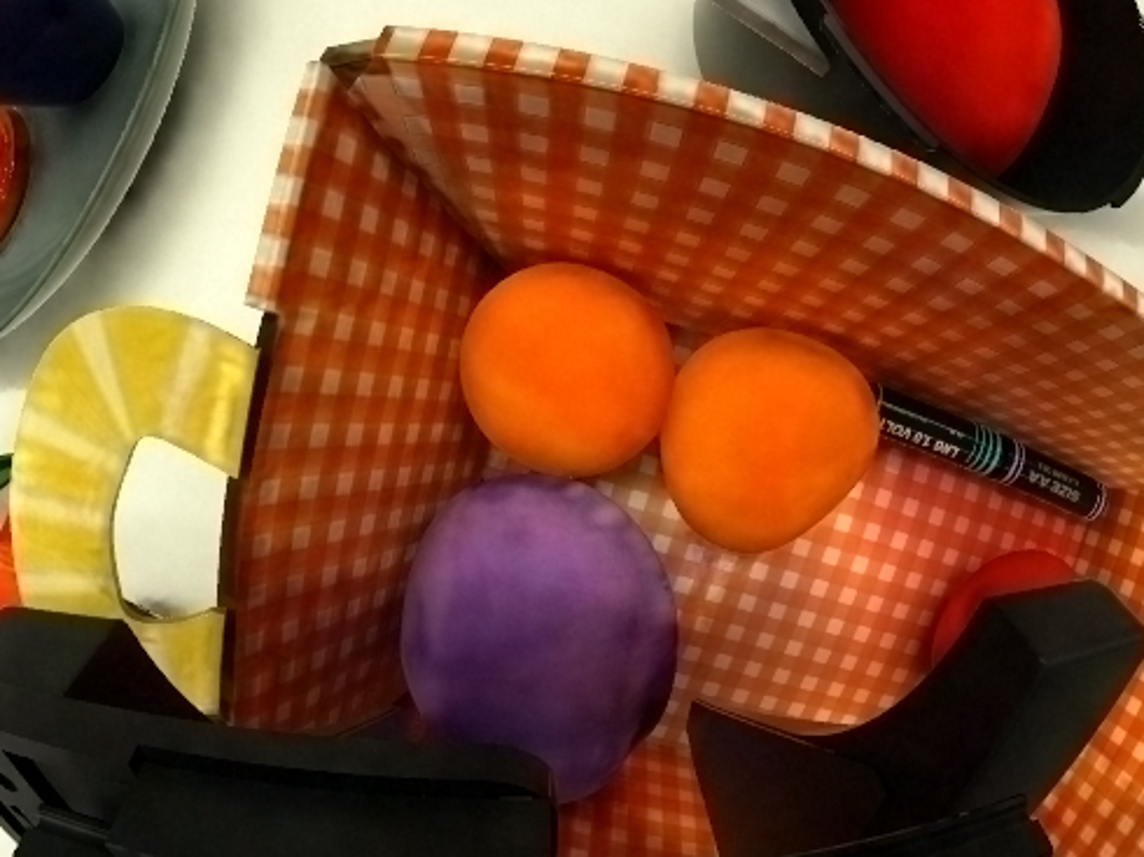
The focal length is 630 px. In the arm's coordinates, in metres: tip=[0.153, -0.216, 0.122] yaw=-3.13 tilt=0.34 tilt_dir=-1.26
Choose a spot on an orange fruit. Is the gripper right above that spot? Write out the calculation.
Orange fruit: at (559, 409)
Where the gripper would land: (560, 651)
Error right in the picture ~ 0.004 m
Error up in the picture ~ 0.079 m
Picture right, in the arm's axes = (cos(yaw), sin(yaw)) = (cos(-3.13), sin(-3.13)) = (-1.000, -0.012)
Picture up, in the arm's axes = (-sin(yaw), cos(yaw)) = (0.012, -1.000)
Move = error right * picture right + error up * picture up = 0.004 * (-1.000, -0.012) + 0.079 * (0.012, -1.000) = (-0.003, -0.079) m
Target = tip + move = (0.153, -0.216) + (-0.003, -0.079) = (0.150, -0.295) m
Length of the move = sqrt((-0.003)**2 + (-0.079)**2) = 0.079 m
Lined up (within 0.02 m)? 0.079 >= 0.02, so no
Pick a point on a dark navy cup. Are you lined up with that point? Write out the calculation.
Dark navy cup: at (61, 31)
Where the gripper would land: (560, 651)
Error right in the picture ~ -0.162 m
Error up in the picture ~ 0.220 m
Picture right, in the arm's axes = (cos(yaw), sin(yaw)) = (cos(-3.13), sin(-3.13)) = (-1.000, -0.012)
Picture up, in the arm's axes = (-sin(yaw), cos(yaw)) = (0.012, -1.000)
Move = error right * picture right + error up * picture up = -0.162 * (-1.000, -0.012) + 0.220 * (0.012, -1.000) = (0.165, -0.218) m
Target = tip + move = (0.153, -0.216) + (0.165, -0.218) = (0.318, -0.434) m
Length of the move = sqrt(0.165**2 + (-0.218)**2) = 0.273 m
Lined up (within 0.02 m)? 0.273 >= 0.02, so no
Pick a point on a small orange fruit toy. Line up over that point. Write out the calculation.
Small orange fruit toy: at (738, 465)
Where the gripper would land: (560, 651)
Error right in the picture ~ 0.043 m
Error up in the picture ~ 0.067 m
Picture right, in the arm's axes = (cos(yaw), sin(yaw)) = (cos(-3.13), sin(-3.13)) = (-1.000, -0.012)
Picture up, in the arm's axes = (-sin(yaw), cos(yaw)) = (0.012, -1.000)
Move = error right * picture right + error up * picture up = 0.043 * (-1.000, -0.012) + 0.067 * (0.012, -1.000) = (-0.042, -0.068) m
Target = tip + move = (0.153, -0.216) + (-0.042, -0.068) = (0.111, -0.284) m
Length of the move = sqrt((-0.042)**2 + (-0.068)**2) = 0.080 m
Already lined up (within 0.02 m)? 0.080 >= 0.02, so no
